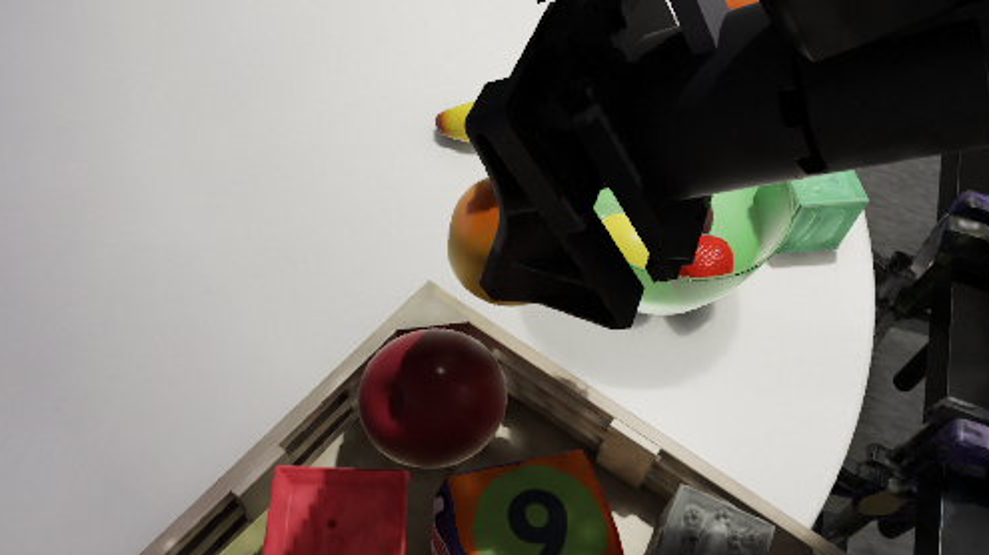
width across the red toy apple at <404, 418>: 7.7 centimeters
